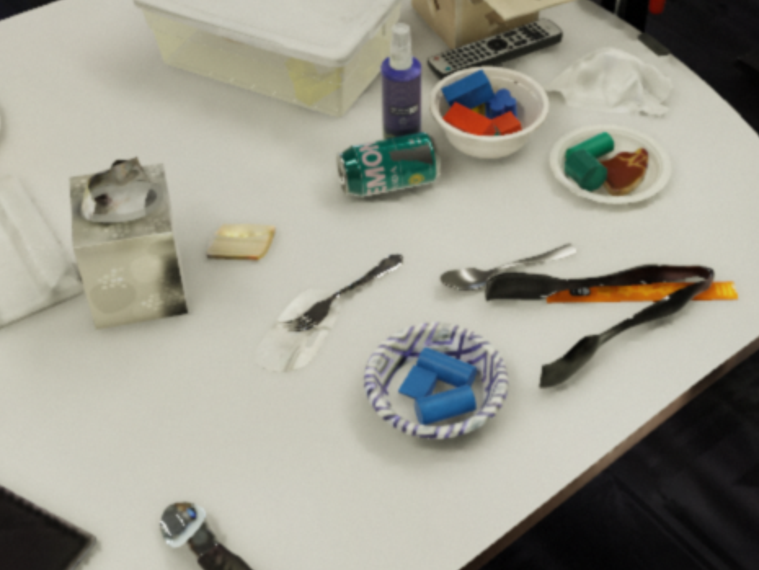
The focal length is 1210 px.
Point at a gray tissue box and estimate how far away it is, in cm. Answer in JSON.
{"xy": [123, 253], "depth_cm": 129.7}
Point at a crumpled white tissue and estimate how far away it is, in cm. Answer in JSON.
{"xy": [608, 71], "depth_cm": 166.2}
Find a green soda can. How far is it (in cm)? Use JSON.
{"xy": [359, 178], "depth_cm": 148.0}
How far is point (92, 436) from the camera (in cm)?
126.3
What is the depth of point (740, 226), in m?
1.48
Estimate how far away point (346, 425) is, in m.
1.27
